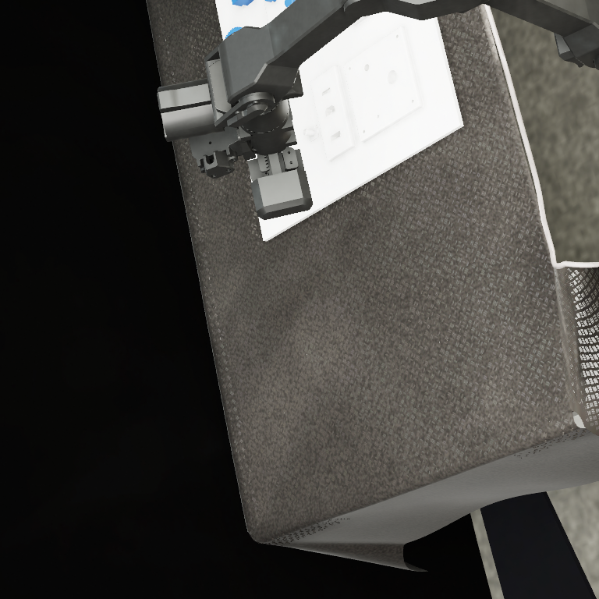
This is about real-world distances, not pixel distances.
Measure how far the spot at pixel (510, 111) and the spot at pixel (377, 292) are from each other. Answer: roughly 30 cm
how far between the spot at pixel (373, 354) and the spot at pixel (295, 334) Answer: roughly 15 cm
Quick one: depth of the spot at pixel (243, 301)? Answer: roughly 204 cm
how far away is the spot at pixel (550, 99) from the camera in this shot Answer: roughly 265 cm
